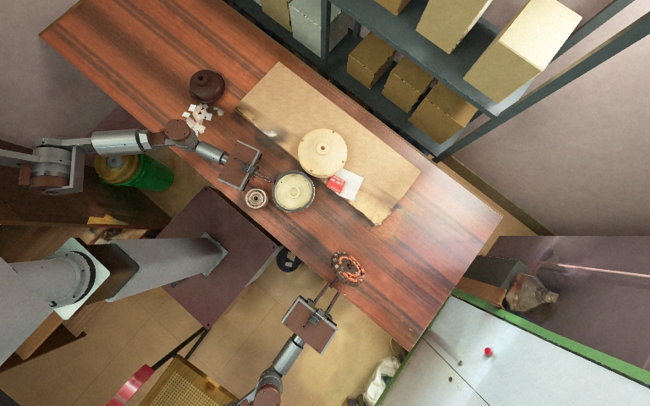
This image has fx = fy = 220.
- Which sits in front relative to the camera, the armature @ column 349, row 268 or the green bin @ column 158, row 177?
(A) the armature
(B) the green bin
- A
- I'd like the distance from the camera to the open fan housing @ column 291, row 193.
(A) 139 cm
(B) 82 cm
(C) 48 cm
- B
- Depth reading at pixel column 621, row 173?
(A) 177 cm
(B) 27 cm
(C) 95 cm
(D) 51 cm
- C
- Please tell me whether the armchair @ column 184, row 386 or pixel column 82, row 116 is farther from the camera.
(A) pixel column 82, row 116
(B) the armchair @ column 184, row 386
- A
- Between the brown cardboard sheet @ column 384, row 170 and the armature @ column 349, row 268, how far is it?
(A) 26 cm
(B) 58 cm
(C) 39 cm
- C
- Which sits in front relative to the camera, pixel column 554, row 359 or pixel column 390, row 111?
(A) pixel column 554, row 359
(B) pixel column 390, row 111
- A
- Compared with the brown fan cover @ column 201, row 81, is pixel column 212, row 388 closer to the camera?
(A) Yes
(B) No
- B
